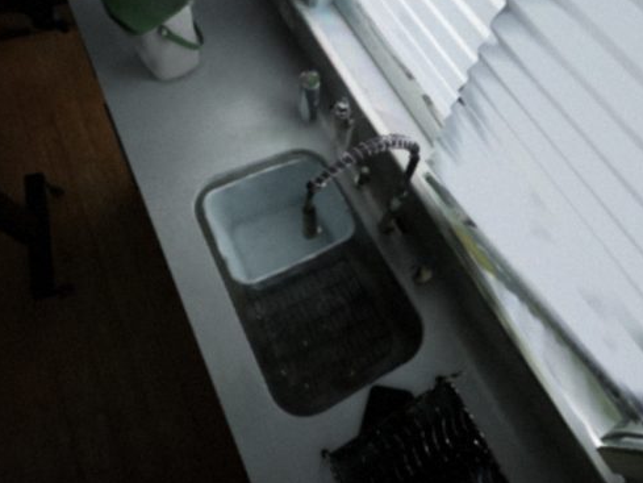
**Question:** In terms of distance to the camera, which is greater: the soap bottle at (343, 130) or the spot at pixel (203, 57)?
**Answer:** The spot at pixel (203, 57).

**Question:** In terms of distance to the camera, which is greater: the dish rack at (405, 446) or the white bin at (157, 0)?
**Answer:** The white bin.

**Question:** In terms of distance to the camera, which is greater: the spot at pixel (171, 390) or the spot at pixel (404, 261)?
**Answer:** The spot at pixel (171, 390).

**Question:** In terms of distance to the camera, which is greater: the spot at pixel (5, 375) or the spot at pixel (163, 169)?
**Answer:** The spot at pixel (5, 375).

**Question:** Looking at this photo, what's the depth of the spot at pixel (370, 133)?
**Answer:** 110.3 cm.

**Question:** How far back from the lens is the spot at pixel (389, 187)?
**Answer:** 112.8 cm.

